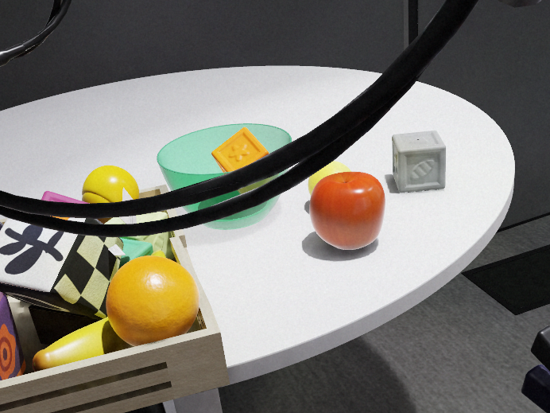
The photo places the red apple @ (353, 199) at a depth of 63.9cm.
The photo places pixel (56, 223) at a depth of 28.4cm.
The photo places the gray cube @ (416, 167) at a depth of 77.0cm.
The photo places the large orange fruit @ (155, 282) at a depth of 48.7cm.
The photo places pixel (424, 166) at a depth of 76.9cm.
